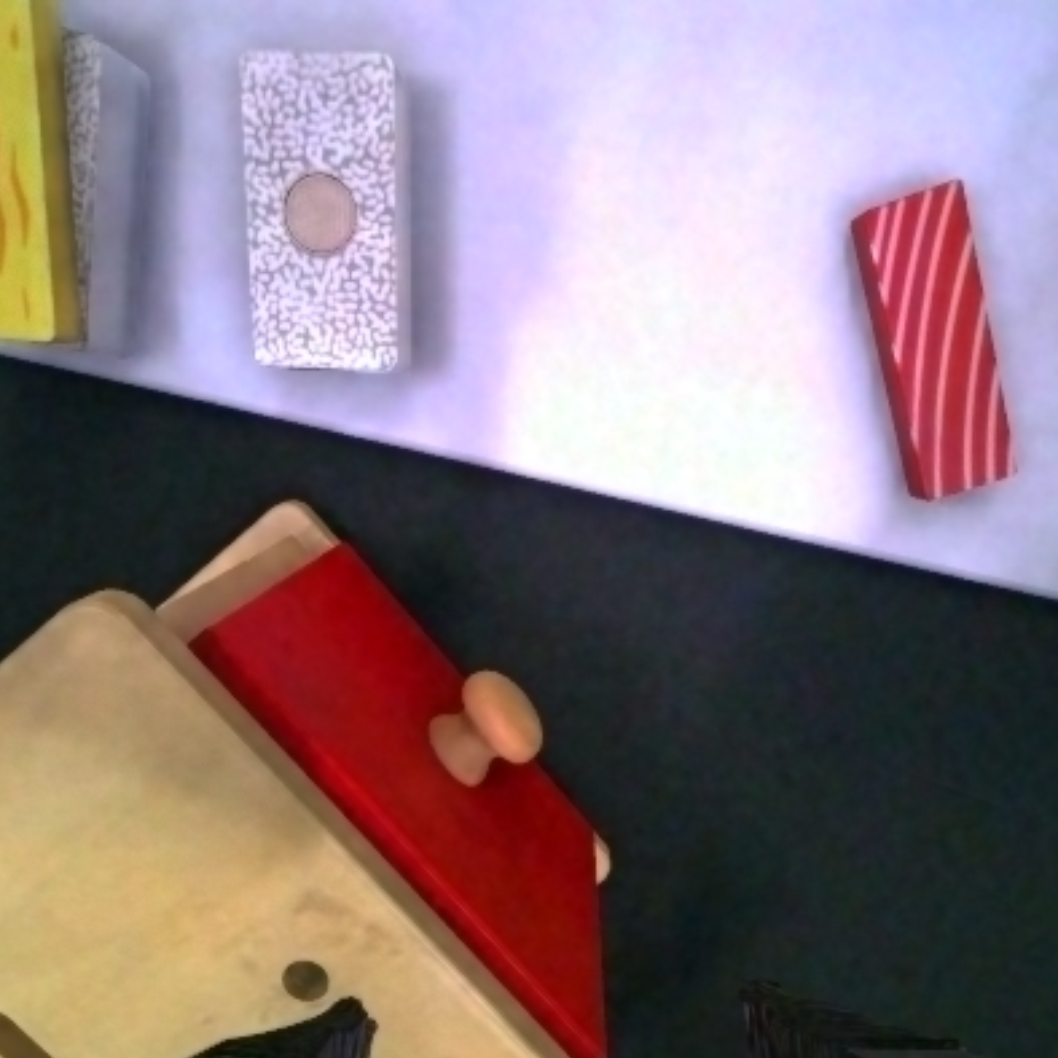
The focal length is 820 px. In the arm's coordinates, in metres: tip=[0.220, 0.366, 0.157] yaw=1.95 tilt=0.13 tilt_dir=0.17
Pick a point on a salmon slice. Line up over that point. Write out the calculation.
Salmon slice: pixel (951, 371)
Where the gripper would land: (561, 672)
Gap right in the picture ~ 0.098 m
Gap up in the picture ~ 0.088 m
Picture right, in the arm's axes = (cos(yaw), sin(yaw)) = (cos(1.95), sin(1.95)) = (-0.370, 0.929)
Picture up, in the arm's axes = (-sin(yaw), cos(yaw)) = (-0.929, -0.370)
Move = gap right * picture right + gap up * picture up = 0.098 * (-0.370, 0.929) + 0.088 * (-0.929, -0.370) = (-0.118, 0.058) m
Target = tip + move = (0.220, 0.366) + (-0.118, 0.058) = (0.102, 0.424) m
Distance to move = sqrt((-0.118)**2 + 0.058**2) = 0.131 m
Lined up already (within 0.02 m)? 0.131 >= 0.02, so no
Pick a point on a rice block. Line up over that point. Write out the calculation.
Rice block: pixel (114, 87)
Where the gripper would land: (561, 672)
Gap right in the picture ~ -0.106 m
Gap up in the picture ~ 0.153 m
Picture right, in the arm's axes = (cos(yaw), sin(yaw)) = (cos(1.95), sin(1.95)) = (-0.370, 0.929)
Picture up, in the arm's axes = (-sin(yaw), cos(yaw)) = (-0.929, -0.370)
Move = gap right * picture right + gap up * picture up = -0.106 * (-0.370, 0.929) + 0.153 * (-0.929, -0.370) = (-0.103, -0.155) m
Target = tip + move = (0.220, 0.366) + (-0.103, -0.155) = (0.117, 0.211) m
Distance to move = sqrt((-0.103)**2 + (-0.155)**2) = 0.186 m
Lined up already (within 0.02 m)? 0.186 >= 0.02, so no
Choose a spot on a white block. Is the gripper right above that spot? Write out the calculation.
White block: pixel (342, 191)
Where the gripper would land: (561, 672)
Gap right in the picture ~ -0.051 m
Gap up in the picture ~ 0.129 m
Picture right, in the arm's axes = (cos(yaw), sin(yaw)) = (cos(1.95), sin(1.95)) = (-0.370, 0.929)
Picture up, in the arm's axes = (-sin(yaw), cos(yaw)) = (-0.929, -0.370)
Move = gap right * picture right + gap up * picture up = -0.051 * (-0.370, 0.929) + 0.129 * (-0.929, -0.370) = (-0.101, -0.095) m
Target = tip + move = (0.220, 0.366) + (-0.101, -0.095) = (0.119, 0.271) m
Distance to move = sqrt((-0.101)**2 + (-0.095)**2) = 0.139 m
Lined up (within 0.02 m)? 0.139 >= 0.02, so no
